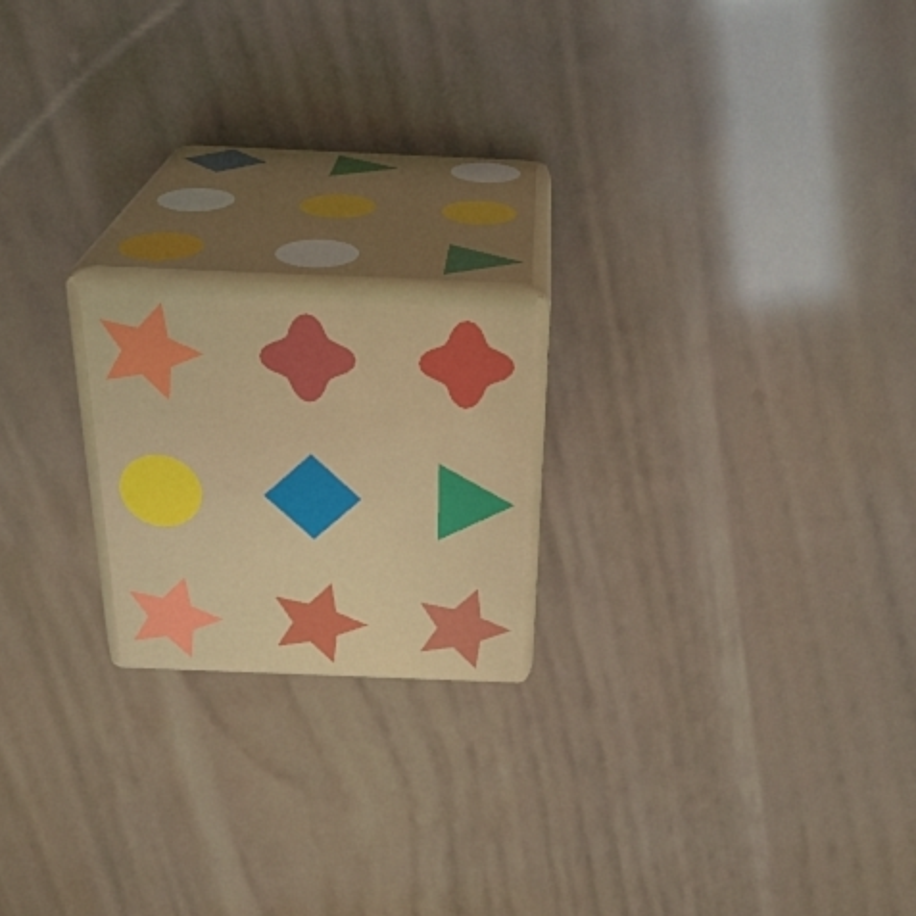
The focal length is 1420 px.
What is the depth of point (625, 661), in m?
0.261
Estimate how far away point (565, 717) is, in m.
0.267
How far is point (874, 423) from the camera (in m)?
0.238
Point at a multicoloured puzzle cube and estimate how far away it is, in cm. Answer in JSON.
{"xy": [250, 306], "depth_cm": 16.7}
